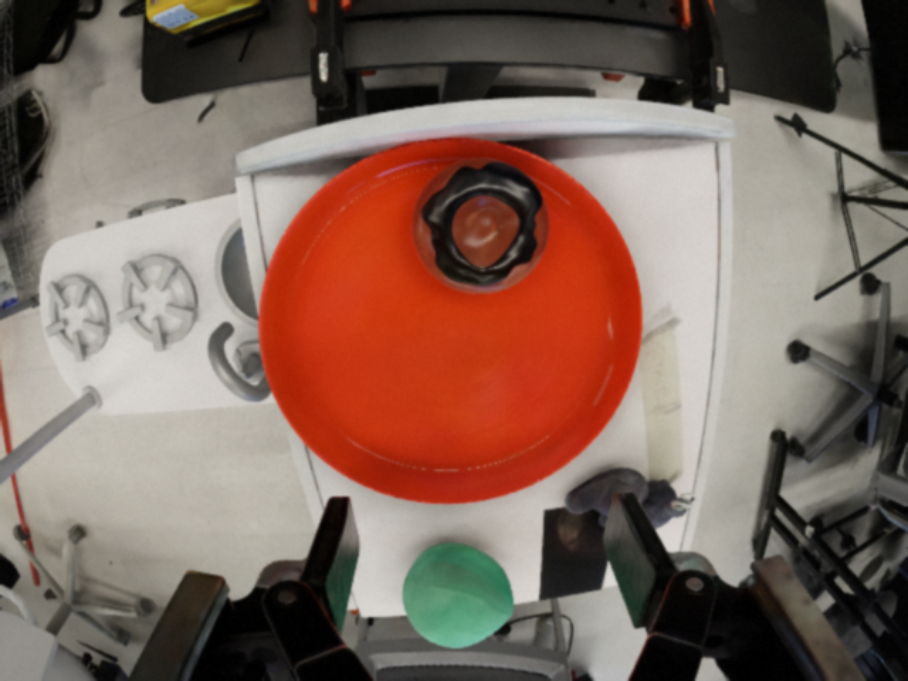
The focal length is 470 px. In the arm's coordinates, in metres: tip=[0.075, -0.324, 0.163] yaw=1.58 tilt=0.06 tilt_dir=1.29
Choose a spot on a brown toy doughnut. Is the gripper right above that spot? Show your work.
Brown toy doughnut: pixel (493, 240)
Where the gripper would land: (460, 381)
Offset right in the picture: about 0.012 m
Offset up in the picture: about 0.073 m
Picture right, in the arm's axes = (cos(yaw), sin(yaw)) = (cos(1.58), sin(1.58)) = (-0.009, 1.000)
Picture up, in the arm's axes = (-sin(yaw), cos(yaw)) = (-1.000, -0.009)
Move = offset right * picture right + offset up * picture up = 0.012 * (-0.009, 1.000) + 0.073 * (-1.000, -0.009) = (-0.073, 0.011) m
New position = tip + move = (0.075, -0.324) + (-0.073, 0.011) = (0.002, -0.313) m
Distance to move = sqrt((-0.073)^2 + 0.011^2) = 0.074 m
Lined up (within 0.02 m)? 0.074 >= 0.02, so no
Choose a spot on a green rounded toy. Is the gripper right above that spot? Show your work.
Green rounded toy: pixel (473, 589)
Where the gripper would land: (460, 381)
Offset right in the picture: about 0.005 m
Offset up in the picture: about -0.110 m
Picture right, in the arm's axes = (cos(yaw), sin(yaw)) = (cos(1.58), sin(1.58)) = (-0.009, 1.000)
Picture up, in the arm's axes = (-sin(yaw), cos(yaw)) = (-1.000, -0.009)
Move = offset right * picture right + offset up * picture up = 0.005 * (-0.009, 1.000) + (-0.110) * (-1.000, -0.009) = (0.110, 0.006) m
New position = tip + move = (0.075, -0.324) + (0.110, 0.006) = (0.185, -0.318) m
Distance to move = sqrt(0.110^2 + 0.006^2) = 0.110 m
Lined up (within 0.02 m)? 0.110 >= 0.02, so no
